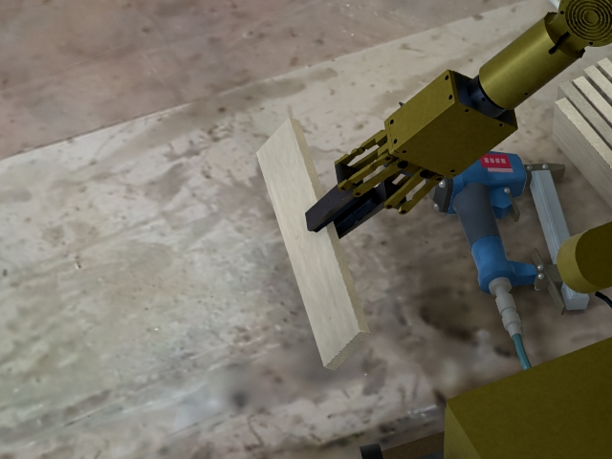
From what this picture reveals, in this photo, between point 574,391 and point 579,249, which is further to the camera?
point 574,391

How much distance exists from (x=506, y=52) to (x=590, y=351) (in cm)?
56.3

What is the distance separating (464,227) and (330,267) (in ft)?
0.670

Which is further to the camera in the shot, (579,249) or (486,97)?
(486,97)

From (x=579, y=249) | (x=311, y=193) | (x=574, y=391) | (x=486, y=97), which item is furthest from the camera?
(x=311, y=193)

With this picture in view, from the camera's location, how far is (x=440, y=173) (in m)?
2.776

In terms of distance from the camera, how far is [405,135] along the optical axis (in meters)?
2.728

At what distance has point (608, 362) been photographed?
2166 mm

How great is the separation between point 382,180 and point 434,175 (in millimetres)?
52

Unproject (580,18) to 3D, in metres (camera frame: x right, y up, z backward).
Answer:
(0.249, 0.191, -2.629)

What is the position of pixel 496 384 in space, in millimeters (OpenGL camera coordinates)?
(142, -115, -2155)

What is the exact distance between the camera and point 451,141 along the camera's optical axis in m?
2.735

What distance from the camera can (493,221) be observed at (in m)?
2.956

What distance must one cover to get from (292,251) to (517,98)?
0.315m

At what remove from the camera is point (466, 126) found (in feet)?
8.921

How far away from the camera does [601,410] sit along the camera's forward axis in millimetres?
2137

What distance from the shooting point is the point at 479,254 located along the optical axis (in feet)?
9.616
